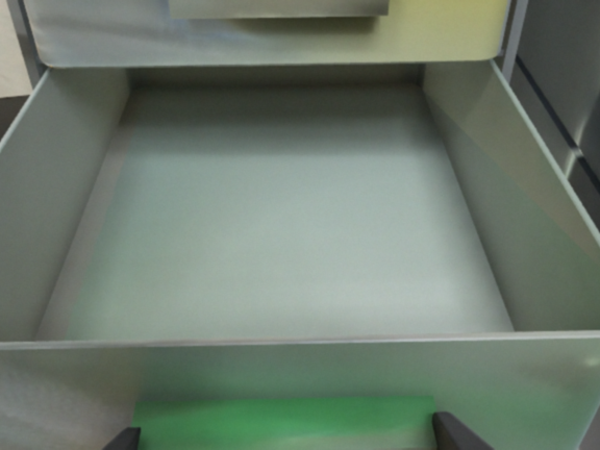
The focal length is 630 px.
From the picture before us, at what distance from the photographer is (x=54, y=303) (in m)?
0.176

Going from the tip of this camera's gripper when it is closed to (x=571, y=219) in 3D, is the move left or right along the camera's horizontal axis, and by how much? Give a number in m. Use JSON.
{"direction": "right", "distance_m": 0.059}

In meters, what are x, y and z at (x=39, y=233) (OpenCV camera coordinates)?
(-0.071, 0.002, 0.170)

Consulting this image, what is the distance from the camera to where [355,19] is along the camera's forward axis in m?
0.165

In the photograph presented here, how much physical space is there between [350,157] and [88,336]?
4.48 inches

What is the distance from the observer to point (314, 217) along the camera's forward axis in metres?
0.206

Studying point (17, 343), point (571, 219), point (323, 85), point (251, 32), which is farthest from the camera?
point (323, 85)

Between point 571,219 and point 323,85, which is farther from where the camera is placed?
point 323,85

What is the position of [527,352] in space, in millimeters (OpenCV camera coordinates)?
(38, 21, 106)

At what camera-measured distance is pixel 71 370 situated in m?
0.106

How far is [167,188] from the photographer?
0.218 m

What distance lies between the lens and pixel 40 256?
17.0 cm

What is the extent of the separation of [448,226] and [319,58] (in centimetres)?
6.9

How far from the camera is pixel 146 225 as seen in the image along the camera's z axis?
0.664 feet

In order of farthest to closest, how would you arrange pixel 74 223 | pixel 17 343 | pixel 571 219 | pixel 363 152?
pixel 363 152 → pixel 74 223 → pixel 571 219 → pixel 17 343

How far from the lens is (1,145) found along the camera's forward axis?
0.149 m

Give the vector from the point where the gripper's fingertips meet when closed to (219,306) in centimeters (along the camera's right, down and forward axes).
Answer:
(-2.0, -1.7, 6.4)

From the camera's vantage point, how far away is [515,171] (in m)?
0.165

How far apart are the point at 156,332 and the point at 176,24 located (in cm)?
8.1

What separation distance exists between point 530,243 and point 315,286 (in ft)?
0.195

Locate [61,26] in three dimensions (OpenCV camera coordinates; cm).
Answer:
(-6.2, -5.2, 16.4)

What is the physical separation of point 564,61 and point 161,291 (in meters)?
0.144

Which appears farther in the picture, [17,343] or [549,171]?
[549,171]

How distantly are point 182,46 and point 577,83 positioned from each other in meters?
0.118

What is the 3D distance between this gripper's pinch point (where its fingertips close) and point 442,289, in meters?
0.084

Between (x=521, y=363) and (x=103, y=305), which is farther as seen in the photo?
(x=103, y=305)
